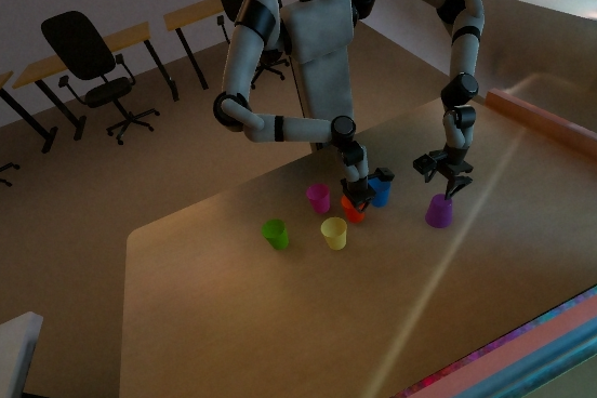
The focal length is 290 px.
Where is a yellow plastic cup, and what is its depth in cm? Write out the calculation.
Pixel: (337, 239)
Edges: (334, 217), (334, 249)
Size in the image = 249 - 217 = 32 px
True size ≈ 10.0 cm
Distance = focal length × true size / size in the image = 290 × 10.0 / 32 = 90.6 cm
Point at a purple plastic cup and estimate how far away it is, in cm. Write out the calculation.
Pixel: (434, 217)
Edges: (438, 193), (438, 227)
Size in the image = 227 - 193 = 34 px
True size ≈ 10.4 cm
Distance = focal length × true size / size in the image = 290 × 10.4 / 34 = 88.7 cm
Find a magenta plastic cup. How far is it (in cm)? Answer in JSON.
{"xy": [320, 193], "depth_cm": 103.3}
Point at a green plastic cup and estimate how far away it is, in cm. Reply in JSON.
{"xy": [276, 227], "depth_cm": 97.0}
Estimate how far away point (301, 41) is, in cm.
81.5
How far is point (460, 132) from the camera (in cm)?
70.3
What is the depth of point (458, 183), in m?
0.735
